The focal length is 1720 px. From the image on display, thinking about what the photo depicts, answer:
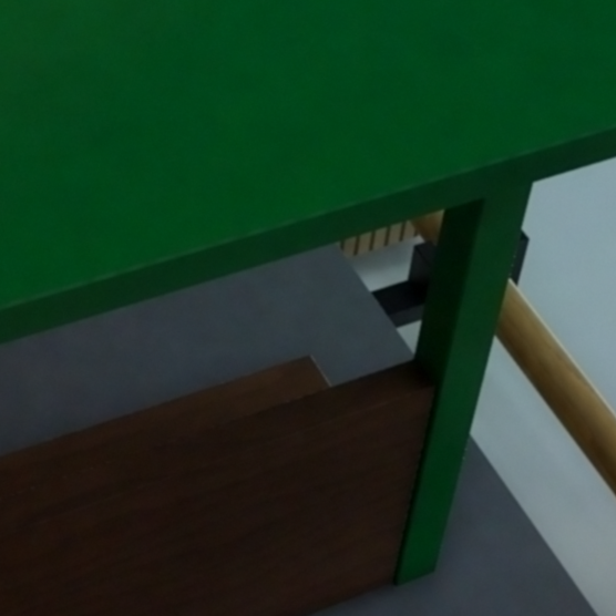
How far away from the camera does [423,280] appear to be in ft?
1.168

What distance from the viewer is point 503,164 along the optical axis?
16.6 centimetres

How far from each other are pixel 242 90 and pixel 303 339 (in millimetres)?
161

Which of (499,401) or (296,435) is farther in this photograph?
(499,401)

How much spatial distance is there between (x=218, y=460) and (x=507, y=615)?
7.3 centimetres

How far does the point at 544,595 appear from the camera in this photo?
29.2 cm

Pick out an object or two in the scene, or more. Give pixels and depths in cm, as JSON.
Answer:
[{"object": "broom", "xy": [602, 450], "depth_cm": 32.7}]

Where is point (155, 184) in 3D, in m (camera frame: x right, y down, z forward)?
(-0.014, -0.011, 0.158)

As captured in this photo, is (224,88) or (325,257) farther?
(325,257)

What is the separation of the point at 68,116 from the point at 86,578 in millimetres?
100

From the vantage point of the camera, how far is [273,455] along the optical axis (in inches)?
9.68

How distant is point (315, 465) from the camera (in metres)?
0.253

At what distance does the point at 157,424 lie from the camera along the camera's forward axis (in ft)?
0.924

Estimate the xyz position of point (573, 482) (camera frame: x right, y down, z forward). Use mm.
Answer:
(56, 37, 366)

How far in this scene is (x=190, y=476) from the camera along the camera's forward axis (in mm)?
240

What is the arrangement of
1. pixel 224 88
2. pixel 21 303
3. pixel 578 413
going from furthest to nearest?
pixel 578 413
pixel 224 88
pixel 21 303

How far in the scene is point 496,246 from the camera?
0.233 meters
